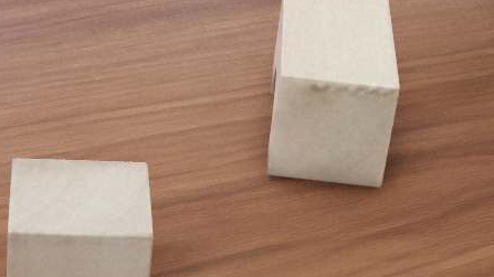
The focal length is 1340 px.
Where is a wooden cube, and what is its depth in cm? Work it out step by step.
Pixel: (77, 233)
Edge pixels: (6, 254), (151, 259)
Apparent size = √((151 - 6)² + (259 - 254)²) = 145 px
Real size ≈ 2.8 cm
Distance = focal length · real size / apparent size = 1340 · 2.8 / 145 = 25.9 cm
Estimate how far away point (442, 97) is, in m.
0.387
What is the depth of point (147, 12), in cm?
42.7
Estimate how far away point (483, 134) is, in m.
0.369
